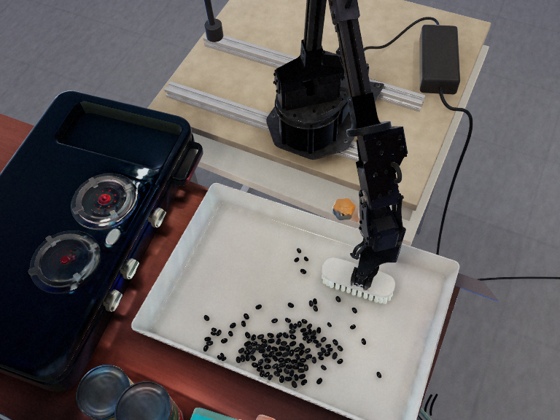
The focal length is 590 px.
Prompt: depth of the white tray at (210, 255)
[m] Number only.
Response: 0.864

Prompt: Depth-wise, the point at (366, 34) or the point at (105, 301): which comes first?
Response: point at (105, 301)

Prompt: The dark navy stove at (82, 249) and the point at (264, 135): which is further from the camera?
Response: point at (264, 135)

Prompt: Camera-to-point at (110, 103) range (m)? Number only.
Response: 0.949

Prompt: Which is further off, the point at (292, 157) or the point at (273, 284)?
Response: point at (292, 157)

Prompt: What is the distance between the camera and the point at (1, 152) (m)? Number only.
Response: 0.988

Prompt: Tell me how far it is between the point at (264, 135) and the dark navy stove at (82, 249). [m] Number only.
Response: 0.355

